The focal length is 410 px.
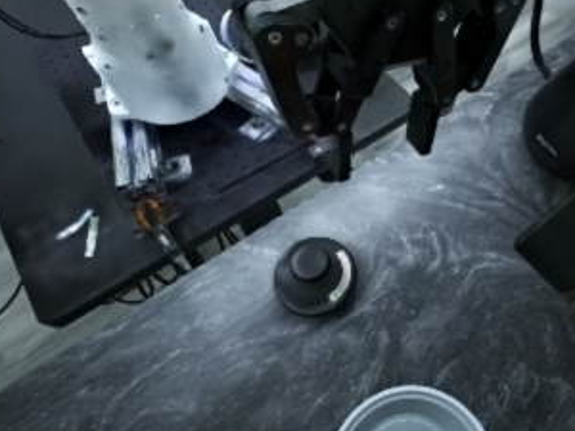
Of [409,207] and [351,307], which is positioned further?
[409,207]

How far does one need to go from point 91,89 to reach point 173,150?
20.1cm

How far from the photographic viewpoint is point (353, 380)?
0.370 metres

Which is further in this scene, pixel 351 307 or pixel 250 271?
pixel 250 271

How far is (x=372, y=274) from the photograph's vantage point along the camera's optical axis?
412mm

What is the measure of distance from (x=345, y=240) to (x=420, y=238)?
3.12 inches

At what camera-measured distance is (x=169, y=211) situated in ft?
2.106

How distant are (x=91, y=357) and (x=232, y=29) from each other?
0.604 m

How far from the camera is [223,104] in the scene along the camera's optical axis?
72.5 centimetres

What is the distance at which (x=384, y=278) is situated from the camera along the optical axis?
0.407 m

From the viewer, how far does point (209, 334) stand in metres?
0.424

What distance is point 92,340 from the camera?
449mm

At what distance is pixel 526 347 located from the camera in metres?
0.342

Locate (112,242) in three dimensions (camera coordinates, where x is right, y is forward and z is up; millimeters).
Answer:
(-214, 652, -36)

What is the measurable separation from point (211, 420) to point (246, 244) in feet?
0.536

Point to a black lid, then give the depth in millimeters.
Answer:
(299, 269), 383 millimeters

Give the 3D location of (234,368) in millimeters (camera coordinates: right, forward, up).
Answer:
(-37, 403, -138)
